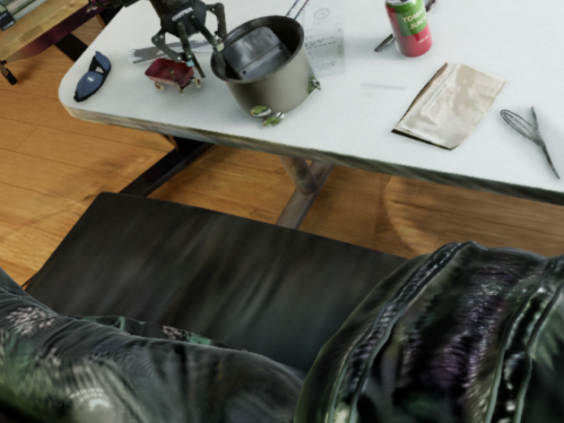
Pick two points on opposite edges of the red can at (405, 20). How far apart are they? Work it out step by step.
Real size ≈ 6.4 cm
Edge pixels: (390, 24), (426, 15)
Size in pixels = sqrt((426 - 390)^2 + (24 - 15)^2) = 37 px
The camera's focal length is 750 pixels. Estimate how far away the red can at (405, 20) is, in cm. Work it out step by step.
Distance = focal length * real size / size in pixels = 750 * 6.4 / 37 = 129.7 cm
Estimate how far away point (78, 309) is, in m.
1.475
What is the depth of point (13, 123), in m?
2.850
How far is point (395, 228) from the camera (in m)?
2.044
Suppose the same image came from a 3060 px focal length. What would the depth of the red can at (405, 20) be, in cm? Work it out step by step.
Distance = focal length * real size / size in pixels = 3060 * 6.4 / 37 = 529.3 cm
